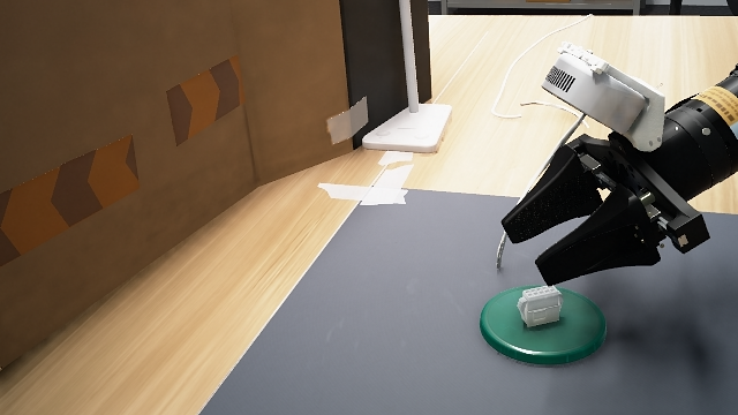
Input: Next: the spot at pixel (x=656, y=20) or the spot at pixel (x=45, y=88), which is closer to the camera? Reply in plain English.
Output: Weighing the spot at pixel (x=656, y=20) against the spot at pixel (x=45, y=88) for camera distance, the nearer is the spot at pixel (x=45, y=88).
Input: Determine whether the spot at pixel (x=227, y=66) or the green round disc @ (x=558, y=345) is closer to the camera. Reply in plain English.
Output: Of the spot at pixel (x=227, y=66) and the green round disc @ (x=558, y=345), the one in front from the camera's view is the green round disc @ (x=558, y=345).
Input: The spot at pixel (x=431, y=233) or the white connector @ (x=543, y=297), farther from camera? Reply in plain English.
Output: When the spot at pixel (x=431, y=233) and the white connector @ (x=543, y=297) are compared by camera distance, the farther is the spot at pixel (x=431, y=233).
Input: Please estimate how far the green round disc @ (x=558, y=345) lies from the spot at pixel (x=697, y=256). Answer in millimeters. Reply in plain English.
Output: distance from the green round disc @ (x=558, y=345) to the spot at pixel (x=697, y=256) is roughly 175 millimetres
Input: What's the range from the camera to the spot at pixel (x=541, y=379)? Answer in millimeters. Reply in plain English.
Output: From where the picture was taken, the spot at pixel (x=541, y=379) is about 500 millimetres away.
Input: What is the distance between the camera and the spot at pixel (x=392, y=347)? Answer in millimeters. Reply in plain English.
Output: The estimated depth of the spot at pixel (x=392, y=347) from the camera is 542 millimetres.
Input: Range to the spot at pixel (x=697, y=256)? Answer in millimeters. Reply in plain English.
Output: From where the picture was taken, the spot at pixel (x=697, y=256) is about 616 millimetres away.
